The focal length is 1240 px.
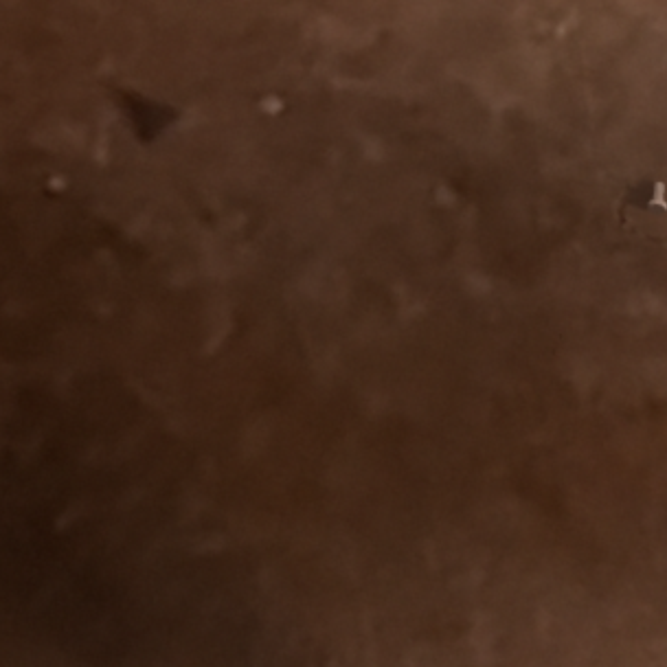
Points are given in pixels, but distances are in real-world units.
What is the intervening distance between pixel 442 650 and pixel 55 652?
43 millimetres

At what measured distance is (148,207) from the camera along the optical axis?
6.20 inches

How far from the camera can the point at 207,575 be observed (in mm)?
145

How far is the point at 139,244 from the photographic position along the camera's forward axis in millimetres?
156

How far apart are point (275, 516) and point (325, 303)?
0.086 ft

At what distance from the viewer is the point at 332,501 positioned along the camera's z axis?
0.479 ft

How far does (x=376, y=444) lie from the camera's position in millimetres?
147

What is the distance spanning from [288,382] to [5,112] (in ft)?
0.168

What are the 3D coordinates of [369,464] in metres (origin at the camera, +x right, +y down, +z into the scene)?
(0.004, 0.015, 0.147)

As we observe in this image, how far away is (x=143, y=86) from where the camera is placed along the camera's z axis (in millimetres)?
162

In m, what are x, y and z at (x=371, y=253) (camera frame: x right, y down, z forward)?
(0.005, -0.010, 0.153)

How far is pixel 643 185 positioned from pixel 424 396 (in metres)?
0.038

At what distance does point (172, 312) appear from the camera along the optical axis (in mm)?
154

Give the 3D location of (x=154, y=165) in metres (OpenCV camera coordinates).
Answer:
(-0.022, -0.021, 0.159)

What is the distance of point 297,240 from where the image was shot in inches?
6.09

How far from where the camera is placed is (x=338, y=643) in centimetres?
14.2

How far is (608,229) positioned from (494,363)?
22mm
